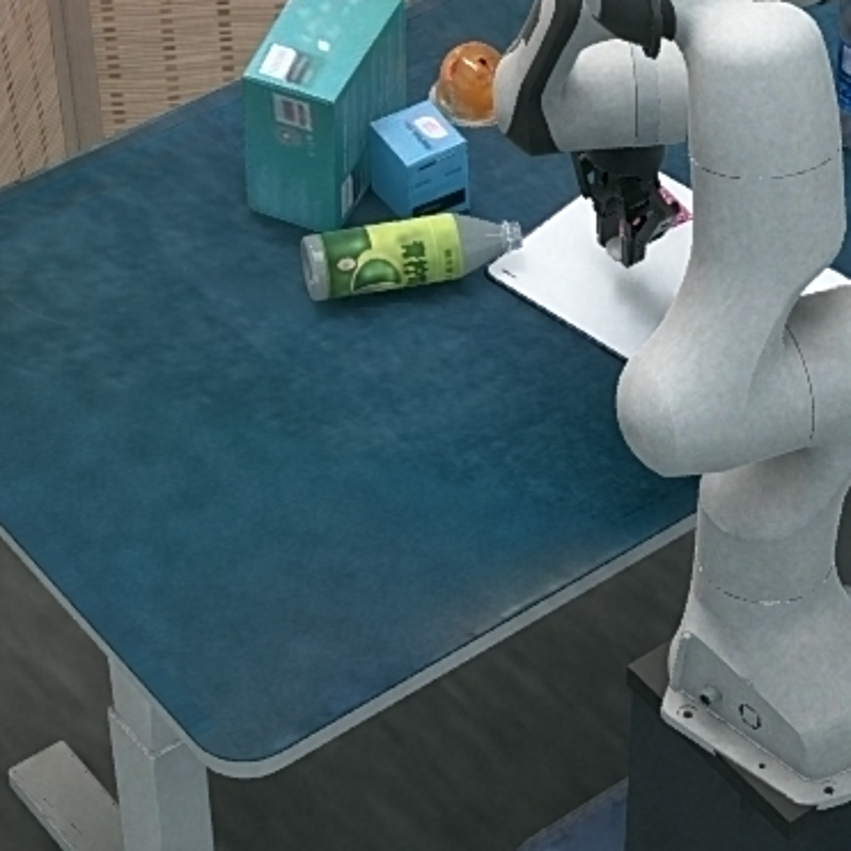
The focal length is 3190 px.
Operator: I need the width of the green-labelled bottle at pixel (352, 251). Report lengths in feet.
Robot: 0.2
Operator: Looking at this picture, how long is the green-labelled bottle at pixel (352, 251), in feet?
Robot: 0.7
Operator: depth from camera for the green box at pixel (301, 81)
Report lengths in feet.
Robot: 9.6
